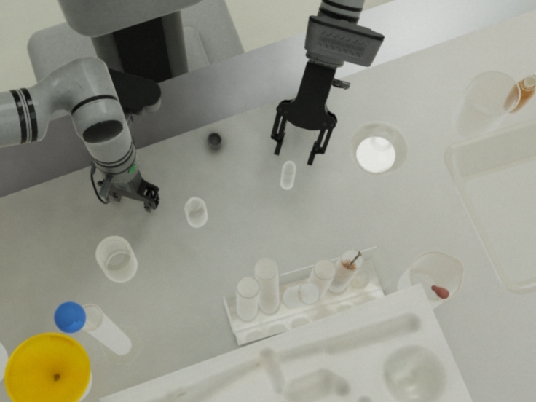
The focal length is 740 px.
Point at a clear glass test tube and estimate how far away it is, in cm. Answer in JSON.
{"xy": [250, 293], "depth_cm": 106.5}
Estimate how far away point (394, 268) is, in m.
1.14
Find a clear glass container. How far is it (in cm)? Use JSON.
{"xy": [365, 156], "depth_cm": 113.8}
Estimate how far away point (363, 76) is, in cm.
121.9
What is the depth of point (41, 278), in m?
1.17
